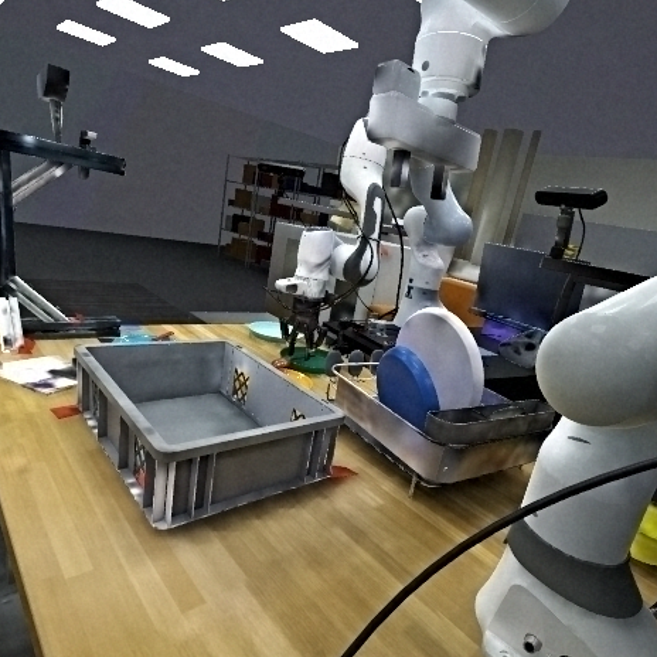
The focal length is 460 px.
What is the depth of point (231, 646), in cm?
44.2
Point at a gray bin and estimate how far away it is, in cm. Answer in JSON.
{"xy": [189, 402], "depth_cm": 91.6}
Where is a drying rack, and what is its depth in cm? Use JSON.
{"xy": [473, 436], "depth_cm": 70.5}
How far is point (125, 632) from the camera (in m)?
0.435
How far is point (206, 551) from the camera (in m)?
0.551
